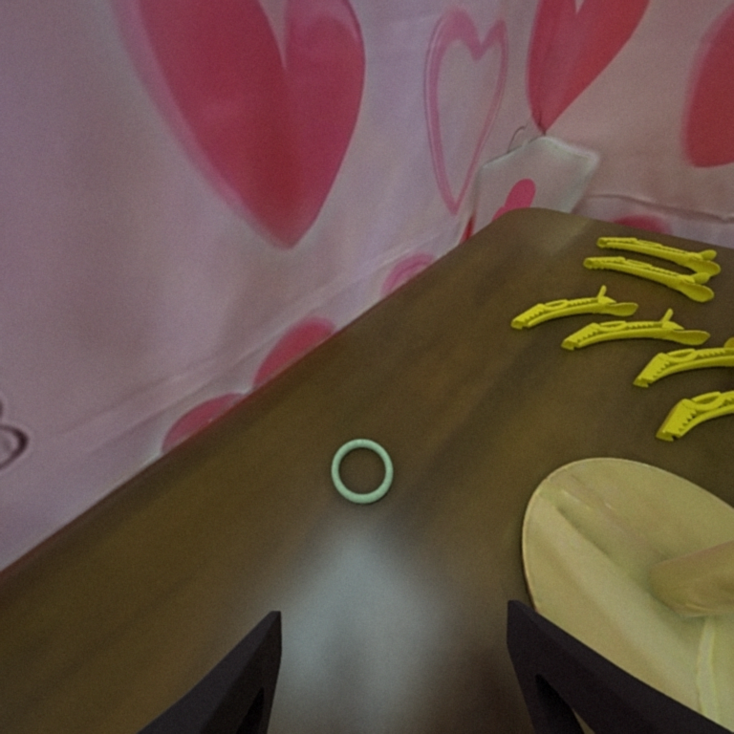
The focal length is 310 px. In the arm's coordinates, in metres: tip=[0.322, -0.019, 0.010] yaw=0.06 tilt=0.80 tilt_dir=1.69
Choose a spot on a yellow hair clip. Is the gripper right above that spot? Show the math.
Yellow hair clip: at (689, 407)
Where the gripper would land: (393, 633)
Error right in the picture ≈ 0.212 m
Error up in the picture ≈ 0.118 m
Picture right, in the arm's axes = (cos(yaw), sin(yaw)) = (cos(0.06), sin(0.06)) = (0.998, 0.060)
Picture up, in the arm's axes = (-sin(yaw), cos(yaw)) = (-0.060, 0.998)
Move = error right · picture right + error up · picture up = 0.212 · (0.998, 0.060) + 0.118 · (-0.060, 0.998) = (0.204, 0.130) m
Goal = tip + move = (0.322, -0.019) + (0.204, 0.130) = (0.526, 0.111) m
Distance to move = √(0.204² + 0.130²) = 0.242 m
Lined up (within 0.02 m)? 0.242 ≥ 0.02, so no
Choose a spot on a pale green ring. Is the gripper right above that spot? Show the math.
Pale green ring: at (387, 463)
Where the gripper would land: (393, 633)
Error right in the picture ≈ 0.000 m
Error up in the picture ≈ 0.085 m
Picture right, in the arm's axes = (cos(yaw), sin(yaw)) = (cos(0.06), sin(0.06)) = (0.998, 0.060)
Picture up, in the arm's axes = (-sin(yaw), cos(yaw)) = (-0.060, 0.998)
Move = error right · picture right + error up · picture up = 0.000 · (0.998, 0.060) + 0.085 · (-0.060, 0.998) = (-0.005, 0.085) m
Goal = tip + move = (0.322, -0.019) + (-0.005, 0.085) = (0.317, 0.066) m
Distance to move = √((-0.005)² + 0.085²) = 0.085 m
Lined up (within 0.02 m)? 0.085 ≥ 0.02, so no
